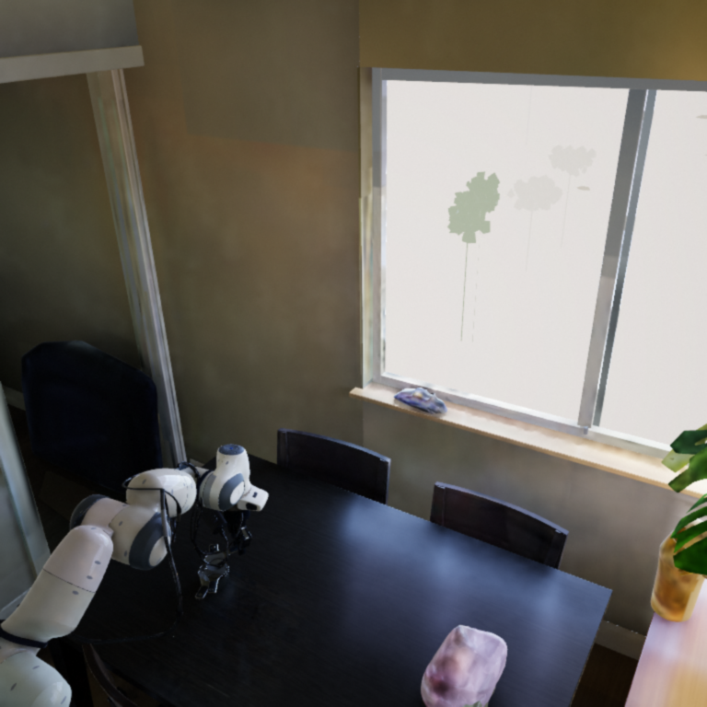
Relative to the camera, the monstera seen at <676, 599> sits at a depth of 185 cm.
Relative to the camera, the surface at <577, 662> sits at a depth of 178 cm.
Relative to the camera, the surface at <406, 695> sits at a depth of 171 cm.
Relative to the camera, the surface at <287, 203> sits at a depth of 268 cm.
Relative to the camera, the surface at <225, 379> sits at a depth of 328 cm.
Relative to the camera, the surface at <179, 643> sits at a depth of 185 cm.
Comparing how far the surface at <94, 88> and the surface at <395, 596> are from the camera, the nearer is the surface at <395, 596>.
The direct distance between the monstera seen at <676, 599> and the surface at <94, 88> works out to 277 cm.
